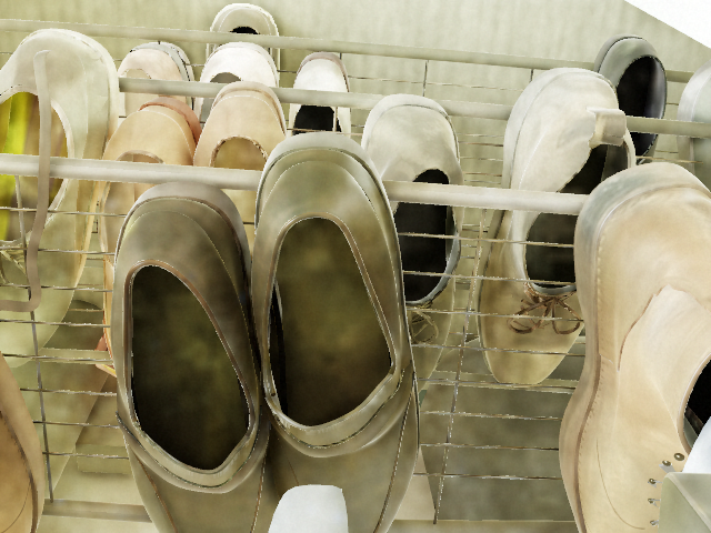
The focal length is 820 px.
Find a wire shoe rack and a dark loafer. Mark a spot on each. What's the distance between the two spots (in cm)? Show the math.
Wire shoe rack: at (522, 198), depth ≈ 51.0 cm
Dark loafer: at (349, 272), depth ≈ 50.0 cm
Offset across the image ≈ 11.8 cm
Depth offset = 51.0 − 50.0 = 1.0 cm
Distance = √(offset across the image² + depth offset²) = √(11.8² + 1.0²) = 11.8 cm
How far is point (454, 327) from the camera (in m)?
1.168
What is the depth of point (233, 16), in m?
0.921
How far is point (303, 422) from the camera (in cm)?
55.2
